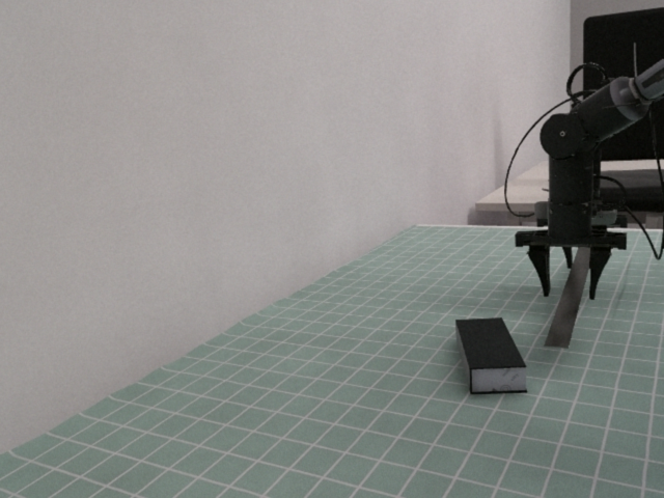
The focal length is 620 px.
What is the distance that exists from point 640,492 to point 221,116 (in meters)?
0.769

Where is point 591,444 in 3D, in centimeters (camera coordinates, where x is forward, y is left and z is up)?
(61.9, -26.0, -19.6)

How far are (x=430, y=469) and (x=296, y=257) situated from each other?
660 mm

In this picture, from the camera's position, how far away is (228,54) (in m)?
1.008

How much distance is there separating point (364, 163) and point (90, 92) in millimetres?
776

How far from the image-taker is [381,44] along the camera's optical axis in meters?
1.508

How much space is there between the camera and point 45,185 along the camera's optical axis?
72.6 centimetres

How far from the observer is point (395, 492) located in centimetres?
57.1

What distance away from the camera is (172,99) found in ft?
2.958

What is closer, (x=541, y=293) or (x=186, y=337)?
(x=186, y=337)

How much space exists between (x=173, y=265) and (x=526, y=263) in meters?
0.731

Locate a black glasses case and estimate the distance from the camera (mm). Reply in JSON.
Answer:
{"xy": [485, 344], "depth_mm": 796}

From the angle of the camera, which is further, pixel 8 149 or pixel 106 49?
pixel 106 49

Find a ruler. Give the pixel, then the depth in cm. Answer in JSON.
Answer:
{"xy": [558, 328], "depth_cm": 82.6}

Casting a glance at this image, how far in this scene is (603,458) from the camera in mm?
596

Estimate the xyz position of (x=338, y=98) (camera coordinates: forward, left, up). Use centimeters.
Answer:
(133.3, -1.5, 32.5)

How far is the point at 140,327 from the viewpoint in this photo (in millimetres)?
864

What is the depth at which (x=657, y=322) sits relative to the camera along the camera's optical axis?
912 millimetres

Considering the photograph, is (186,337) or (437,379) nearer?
(437,379)
